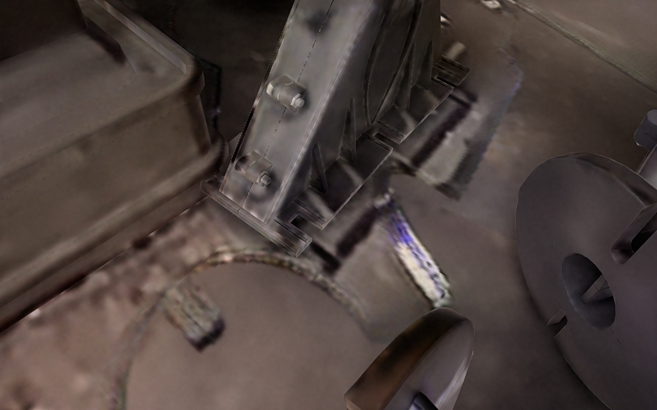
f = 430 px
1. The surface at (375, 88) or the dark grey metal stand located at (342, 47): which one is nearer the camera?
The dark grey metal stand located at (342, 47)
2. Guess how far the surface at (371, 116) is from the lens.
About 28.5 centimeters
3. Looking at this photo, would you say the surface at (286, 26) is nearer to the camera than the surface at (317, 197)? (yes/no)
Yes
